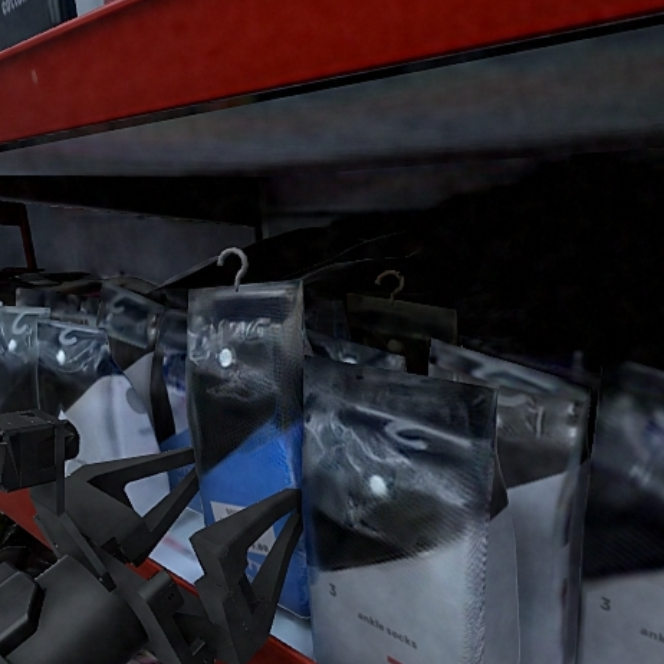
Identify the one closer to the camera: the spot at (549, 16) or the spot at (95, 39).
the spot at (549, 16)
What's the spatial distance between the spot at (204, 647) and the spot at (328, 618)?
about 6.1 centimeters
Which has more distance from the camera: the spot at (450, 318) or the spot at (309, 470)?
the spot at (450, 318)
